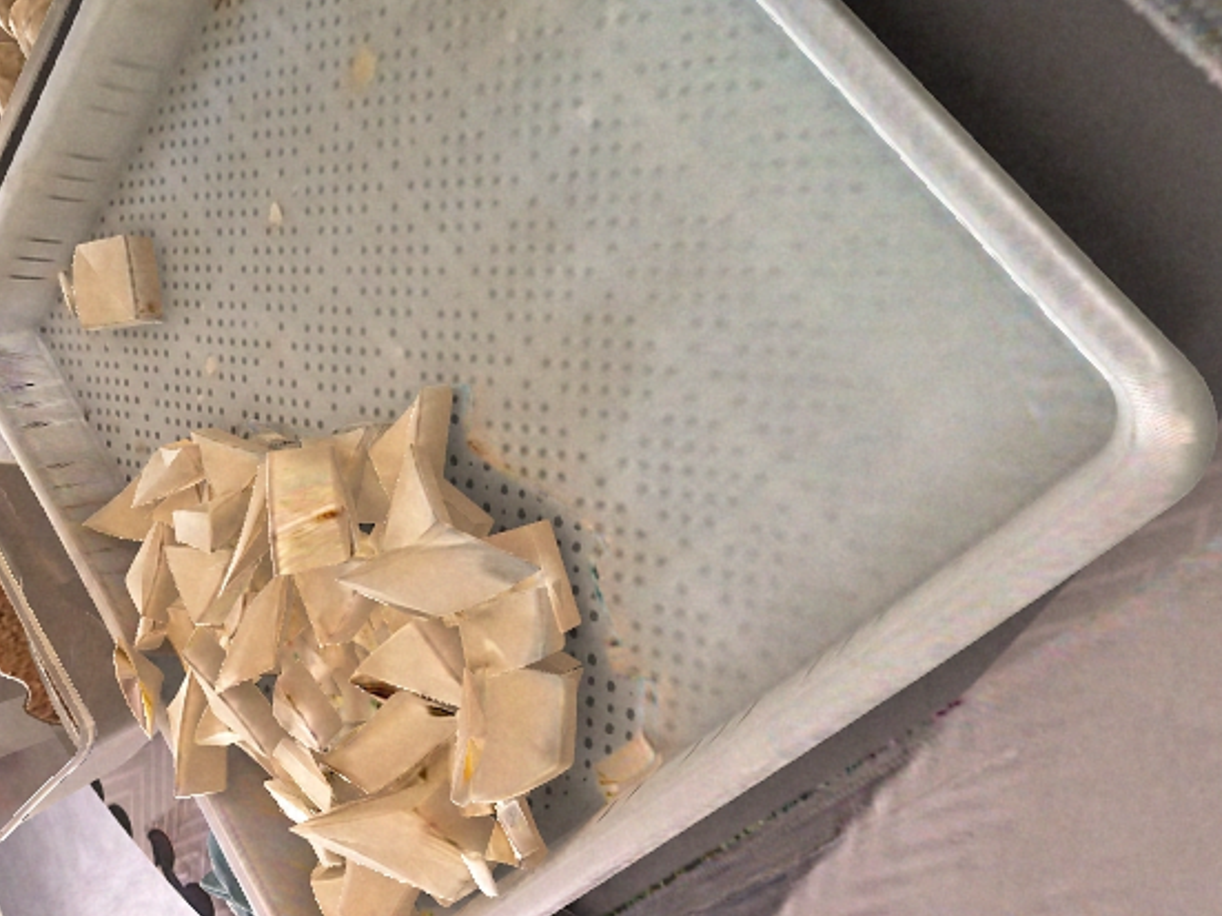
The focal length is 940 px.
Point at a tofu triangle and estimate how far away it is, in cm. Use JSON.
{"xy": [426, 815], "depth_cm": 39.6}
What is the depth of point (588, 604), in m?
0.395
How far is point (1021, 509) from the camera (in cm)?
30.0
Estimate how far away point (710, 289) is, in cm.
35.4
